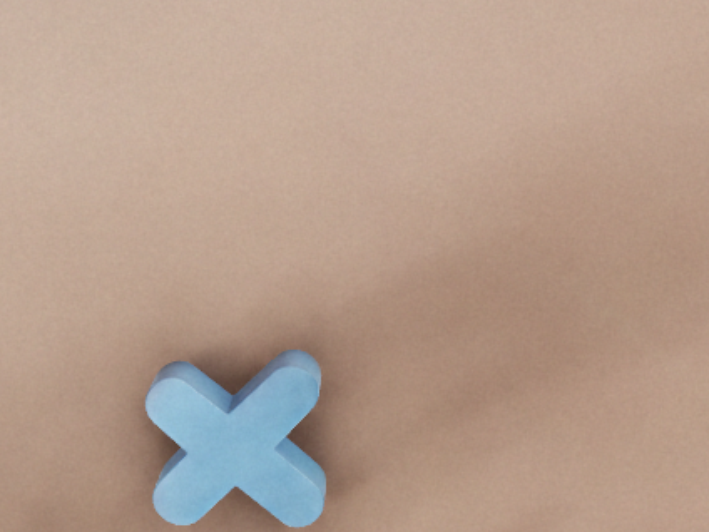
Camera distance of the spot at pixel (x=29, y=482)?
a) 20 centimeters
b) 3 centimeters
c) 10 centimeters
d) 5 centimeters
=> a)
Camera distance of the spot at pixel (x=25, y=519)?
a) 3 centimeters
b) 10 centimeters
c) 20 centimeters
d) 5 centimeters
=> c)
Camera distance of the spot at pixel (x=567, y=502)?
a) 20 centimeters
b) 12 centimeters
c) 33 centimeters
d) 7 centimeters
=> a)
Camera distance of the spot at pixel (x=367, y=517)?
a) 20 centimeters
b) 13 centimeters
=> a)
Camera distance of the spot at pixel (x=699, y=308)?
a) 19 centimeters
b) 28 centimeters
c) 41 centimeters
=> a)
Camera distance of the spot at pixel (x=81, y=499)?
a) 20 centimeters
b) 11 centimeters
=> a)
How far away does the spot at pixel (x=438, y=477) sit from the point where this was shot?
a) 20 centimeters
b) 10 centimeters
=> a)
distance the spot at pixel (x=25, y=519) and the spot at pixel (x=567, y=502)
a) 4 centimeters
b) 8 centimeters
c) 2 centimeters
=> b)
